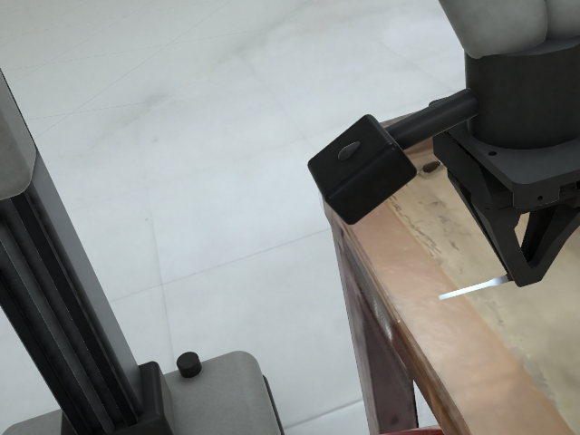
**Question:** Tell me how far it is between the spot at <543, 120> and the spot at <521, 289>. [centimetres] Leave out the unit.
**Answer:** 16.5

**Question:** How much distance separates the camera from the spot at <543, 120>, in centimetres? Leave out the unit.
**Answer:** 27.4

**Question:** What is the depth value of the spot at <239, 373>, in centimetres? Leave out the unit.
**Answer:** 107.1

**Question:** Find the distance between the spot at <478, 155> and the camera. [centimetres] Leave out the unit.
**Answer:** 29.2

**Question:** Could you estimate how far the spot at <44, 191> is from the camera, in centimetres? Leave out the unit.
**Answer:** 74.7

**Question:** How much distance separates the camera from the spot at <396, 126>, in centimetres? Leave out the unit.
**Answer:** 29.0

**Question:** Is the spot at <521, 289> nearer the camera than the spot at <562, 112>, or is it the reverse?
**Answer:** spot at <562, 112>

